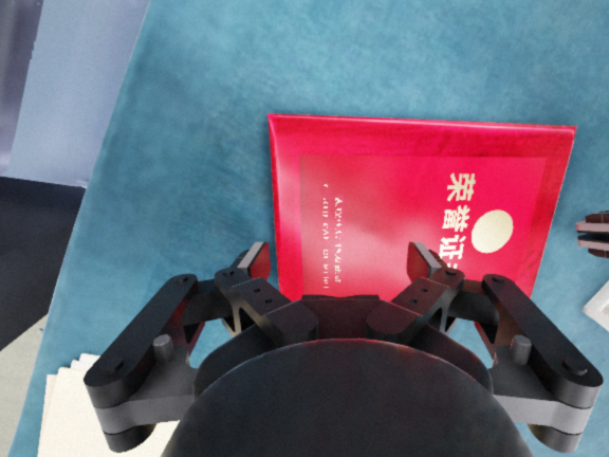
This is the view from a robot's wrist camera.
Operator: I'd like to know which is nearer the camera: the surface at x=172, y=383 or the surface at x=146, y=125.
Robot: the surface at x=172, y=383
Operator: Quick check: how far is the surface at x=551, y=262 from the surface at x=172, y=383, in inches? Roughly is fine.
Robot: 12 inches
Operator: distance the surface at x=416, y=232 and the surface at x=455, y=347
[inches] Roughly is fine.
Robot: 5 inches
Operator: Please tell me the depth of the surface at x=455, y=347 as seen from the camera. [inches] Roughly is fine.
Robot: 3 inches
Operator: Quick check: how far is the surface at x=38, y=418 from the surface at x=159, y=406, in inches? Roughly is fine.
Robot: 9 inches
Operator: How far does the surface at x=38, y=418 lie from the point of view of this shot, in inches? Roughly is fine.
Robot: 9 inches
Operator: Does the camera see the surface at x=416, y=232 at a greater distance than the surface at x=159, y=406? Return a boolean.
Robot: true
